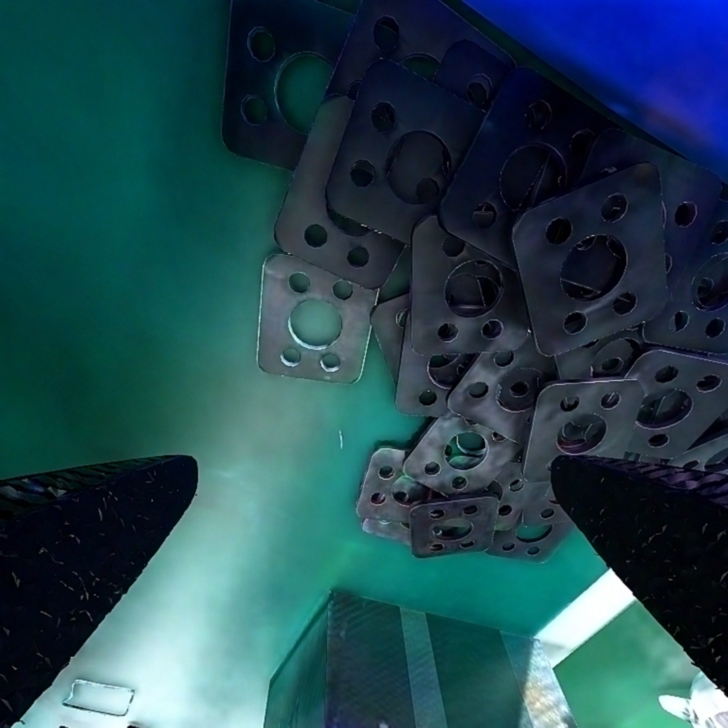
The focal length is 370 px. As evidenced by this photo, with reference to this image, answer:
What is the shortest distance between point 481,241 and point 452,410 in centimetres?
8.2

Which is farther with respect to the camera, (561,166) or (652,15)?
(561,166)

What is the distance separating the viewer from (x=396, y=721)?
0.696ft

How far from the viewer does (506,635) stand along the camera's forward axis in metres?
0.294

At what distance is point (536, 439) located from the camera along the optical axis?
0.585 feet

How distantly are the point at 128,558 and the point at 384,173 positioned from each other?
13.6cm

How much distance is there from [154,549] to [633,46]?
0.177 m

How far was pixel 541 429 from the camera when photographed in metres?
0.176

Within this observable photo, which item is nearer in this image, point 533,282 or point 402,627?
point 533,282

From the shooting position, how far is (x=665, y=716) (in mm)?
390

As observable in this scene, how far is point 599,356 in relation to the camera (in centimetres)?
16.8

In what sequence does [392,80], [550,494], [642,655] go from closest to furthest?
[392,80] → [550,494] → [642,655]

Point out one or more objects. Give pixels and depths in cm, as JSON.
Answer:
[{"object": "dark grey face plate", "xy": [410, 464], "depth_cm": 20.0}]

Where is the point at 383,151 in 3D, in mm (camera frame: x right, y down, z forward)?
(7, -77, 132)

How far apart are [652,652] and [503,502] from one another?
27.0 cm

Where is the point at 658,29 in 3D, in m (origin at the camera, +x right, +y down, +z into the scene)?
(0.074, -0.084, 0.093)

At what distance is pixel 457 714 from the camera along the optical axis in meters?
0.230

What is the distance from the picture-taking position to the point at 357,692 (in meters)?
0.216
